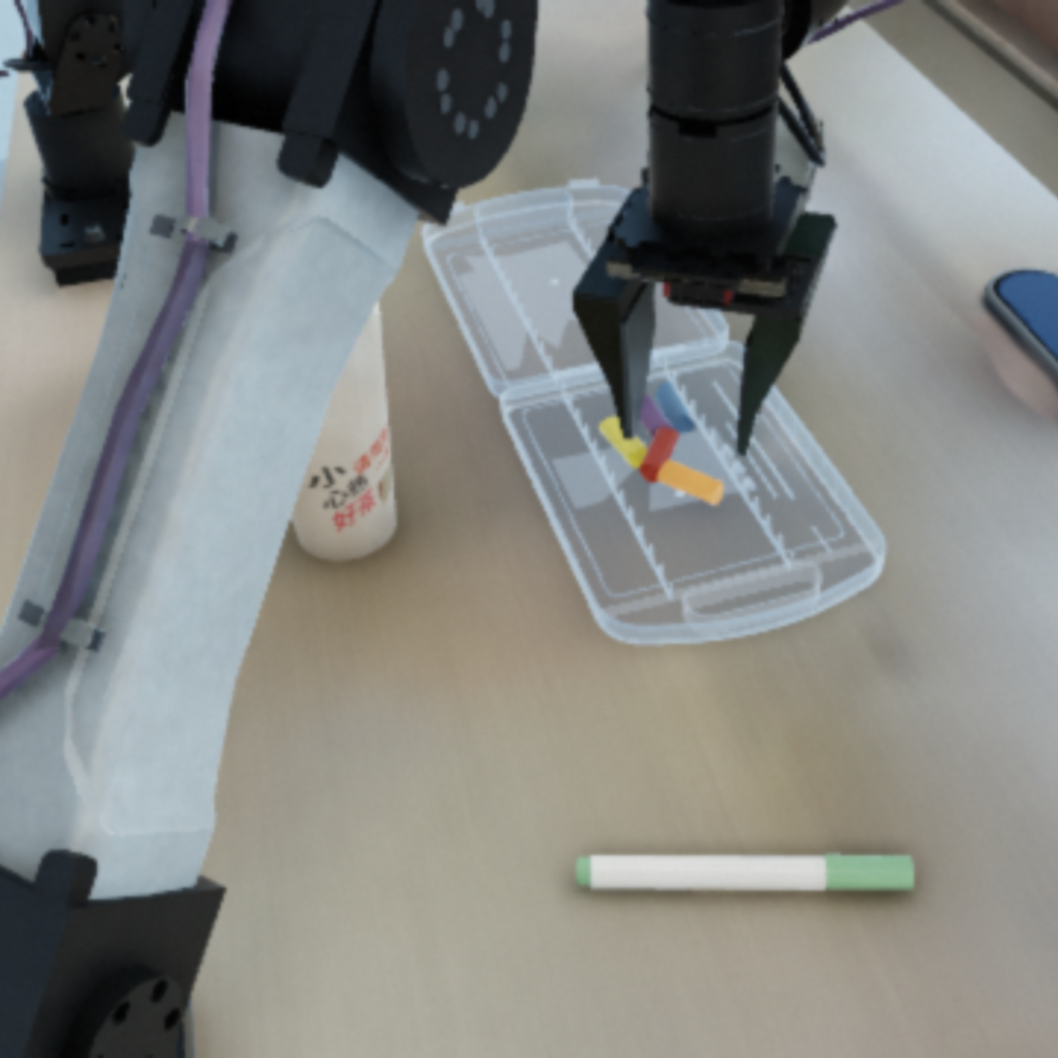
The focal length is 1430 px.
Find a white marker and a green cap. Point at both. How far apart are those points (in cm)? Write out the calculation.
White marker: at (812, 880), depth ≈ 53.7 cm
Green cap: at (839, 877), depth ≈ 53.5 cm
Gap across the image ≈ 1.0 cm
Depth gap = 53.7 - 53.5 = 0.2 cm
Distance = √(gap across the image² + depth gap²) = √(1.0² + 0.2²) = 1.0 cm
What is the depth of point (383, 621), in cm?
66.6
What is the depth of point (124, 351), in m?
0.36
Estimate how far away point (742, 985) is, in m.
0.51
